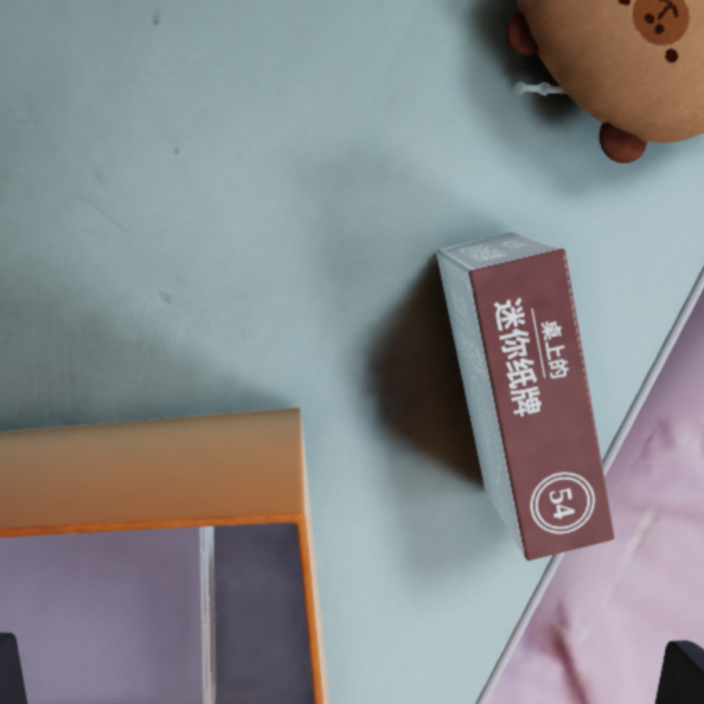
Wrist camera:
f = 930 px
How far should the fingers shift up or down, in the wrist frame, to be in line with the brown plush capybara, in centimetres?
up 6.4 centimetres
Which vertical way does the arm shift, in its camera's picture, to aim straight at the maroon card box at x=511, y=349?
up
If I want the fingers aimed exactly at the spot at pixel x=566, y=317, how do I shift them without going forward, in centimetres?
right 4.2 centimetres, then up 1.6 centimetres
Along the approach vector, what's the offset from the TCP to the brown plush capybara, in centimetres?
10.0 centimetres
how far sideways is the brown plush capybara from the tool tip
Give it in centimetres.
right 5.5 centimetres
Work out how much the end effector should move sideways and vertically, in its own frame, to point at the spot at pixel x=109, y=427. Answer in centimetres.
left 5.5 centimetres, then down 1.8 centimetres
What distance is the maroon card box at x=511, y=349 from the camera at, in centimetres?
17.9 centimetres
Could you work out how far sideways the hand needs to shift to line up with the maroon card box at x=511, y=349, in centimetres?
right 3.1 centimetres
